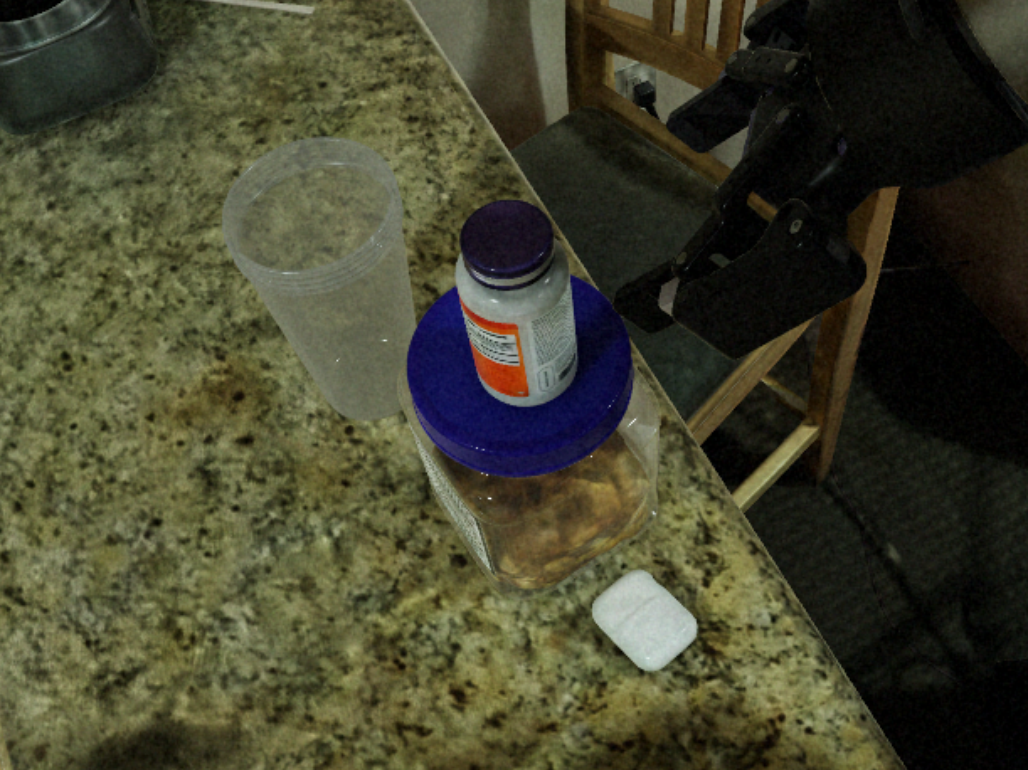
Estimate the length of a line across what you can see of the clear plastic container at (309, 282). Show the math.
Real size ≈ 9.2 cm
Opposite edges: (255, 289), (408, 271)
Size in pixels = sqrt((408 - 255)^2 + (289 - 271)^2) = 154 px
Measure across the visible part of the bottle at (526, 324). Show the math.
Real size ≈ 4.9 cm
Opposite edges: (467, 335), (573, 316)
Size in pixels = sqrt((573 - 467)^2 + (335 - 316)^2) = 108 px
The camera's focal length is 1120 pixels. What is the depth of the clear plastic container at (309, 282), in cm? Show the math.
Depth = focal length * real size / size in pixels = 1120 * 9.2 / 154 = 66.9 cm
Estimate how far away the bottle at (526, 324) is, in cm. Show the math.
Depth = focal length * real size / size in pixels = 1120 * 4.9 / 108 = 50.8 cm
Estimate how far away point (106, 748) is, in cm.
59.9
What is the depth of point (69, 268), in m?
0.847
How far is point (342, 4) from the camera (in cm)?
102.3
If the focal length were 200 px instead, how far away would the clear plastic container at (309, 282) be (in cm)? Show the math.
Depth = focal length * real size / size in pixels = 200 * 9.2 / 154 = 11.9 cm
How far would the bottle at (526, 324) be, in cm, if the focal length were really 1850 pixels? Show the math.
Depth = focal length * real size / size in pixels = 1850 * 4.9 / 108 = 83.9 cm
